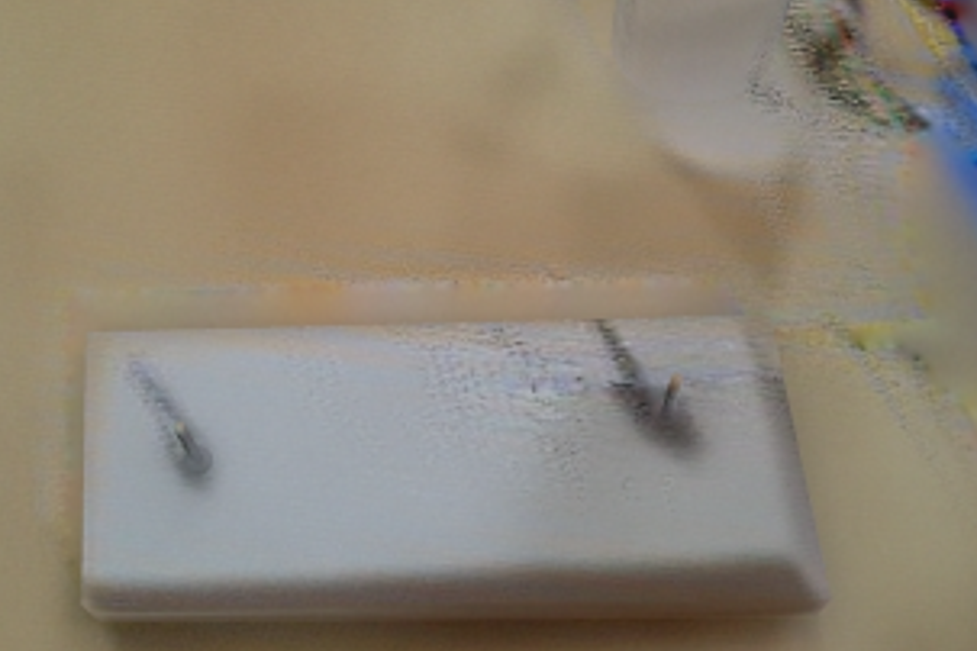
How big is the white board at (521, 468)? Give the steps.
Actual size: about 21.7 cm
Edge pixels: (84, 472), (802, 466)
Size in the image = sqrt((802 - 84)^2 + (472 - 466)^2) = 718 px
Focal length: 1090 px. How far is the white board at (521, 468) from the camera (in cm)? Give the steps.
Distance = focal length * actual size / size in the image = 1090 * 21.7 / 718 = 32.9 cm
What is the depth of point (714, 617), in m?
0.316
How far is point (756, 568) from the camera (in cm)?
30.6
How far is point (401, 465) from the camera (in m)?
0.330
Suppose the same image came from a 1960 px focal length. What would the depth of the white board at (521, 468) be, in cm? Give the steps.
Distance = focal length * actual size / size in the image = 1960 * 21.7 / 718 = 59.2 cm
